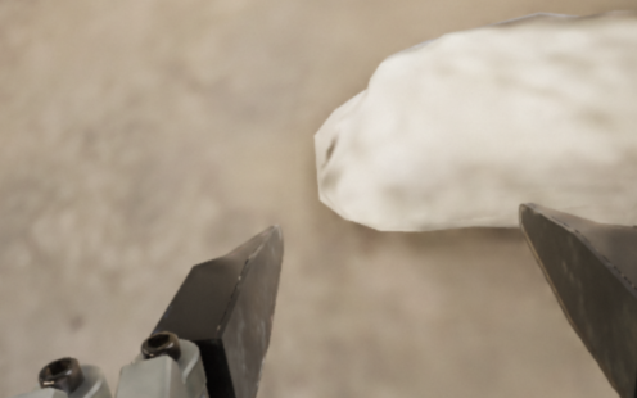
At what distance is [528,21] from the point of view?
0.22 m

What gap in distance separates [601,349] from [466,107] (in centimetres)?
12.4

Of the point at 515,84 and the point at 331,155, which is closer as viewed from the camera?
the point at 515,84

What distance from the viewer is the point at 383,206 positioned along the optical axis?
0.639 feet

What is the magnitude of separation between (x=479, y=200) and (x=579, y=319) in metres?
0.09

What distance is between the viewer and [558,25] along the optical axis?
0.21 m

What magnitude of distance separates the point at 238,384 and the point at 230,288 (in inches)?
0.67

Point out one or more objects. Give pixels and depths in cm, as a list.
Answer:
- large off-white chunk (495, 98): 19.3 cm

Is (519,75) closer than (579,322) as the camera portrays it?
No

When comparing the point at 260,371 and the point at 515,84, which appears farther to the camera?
the point at 515,84

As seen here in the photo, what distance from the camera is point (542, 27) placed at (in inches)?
8.32

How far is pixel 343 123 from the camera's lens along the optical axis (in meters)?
0.23

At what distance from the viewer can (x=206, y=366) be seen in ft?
0.26

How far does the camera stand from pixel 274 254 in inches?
4.85

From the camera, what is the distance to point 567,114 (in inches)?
7.28

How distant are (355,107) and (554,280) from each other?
144 mm

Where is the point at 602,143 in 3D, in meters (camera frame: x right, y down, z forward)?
(0.103, -0.020, 0.179)

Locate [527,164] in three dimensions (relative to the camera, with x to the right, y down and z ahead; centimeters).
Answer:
(7.6, -1.2, 18.0)
